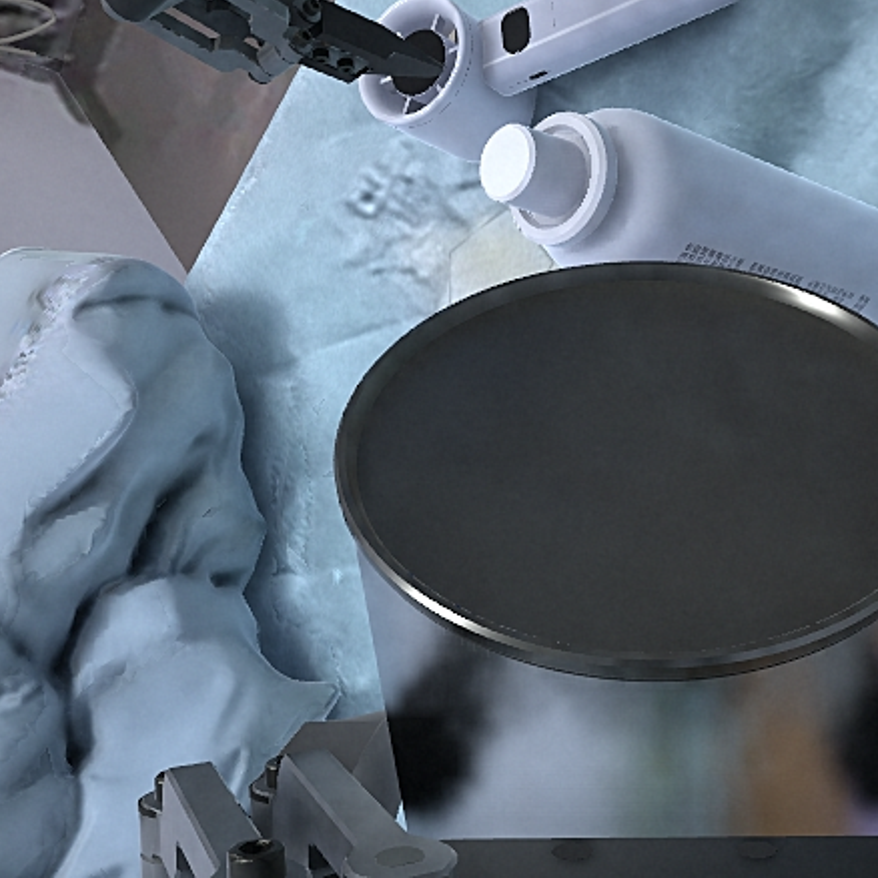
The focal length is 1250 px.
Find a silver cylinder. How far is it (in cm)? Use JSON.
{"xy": [674, 612], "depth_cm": 14.5}
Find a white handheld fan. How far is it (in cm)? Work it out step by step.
Position in the image: (514, 67)
Opposite edges: (363, 100), (737, 0)
Size in the image = √((737 - 363)² + (100 - 0)²) = 387 px
True size ≈ 15.8 cm
Depth = focal length × true size / size in the image = 1250 × 15.8 / 387 = 51.0 cm
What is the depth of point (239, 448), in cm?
65.5
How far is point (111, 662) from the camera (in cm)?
56.3
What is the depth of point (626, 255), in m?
0.300
